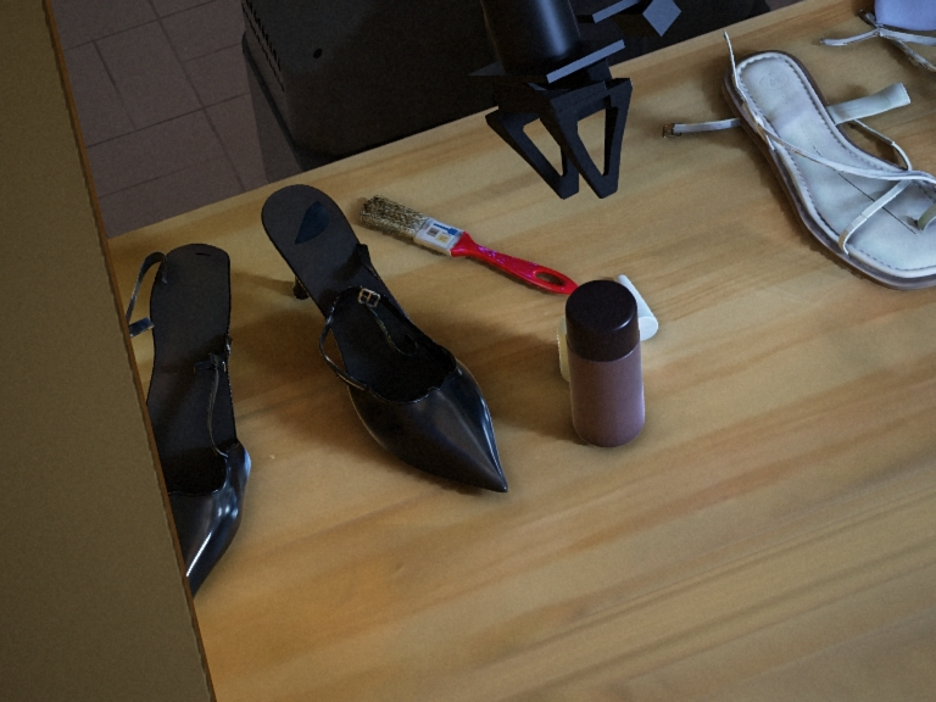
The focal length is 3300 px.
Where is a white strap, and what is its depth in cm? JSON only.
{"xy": [852, 226], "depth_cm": 233.3}
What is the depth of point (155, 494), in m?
1.341
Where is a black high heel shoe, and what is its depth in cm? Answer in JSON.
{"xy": [460, 438], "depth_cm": 222.8}
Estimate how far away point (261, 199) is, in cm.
242.9
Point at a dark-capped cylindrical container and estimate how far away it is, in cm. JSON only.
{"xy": [605, 394], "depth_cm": 220.7}
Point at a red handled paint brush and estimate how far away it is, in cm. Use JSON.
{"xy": [410, 229], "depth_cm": 238.7}
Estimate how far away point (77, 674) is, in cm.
140.6
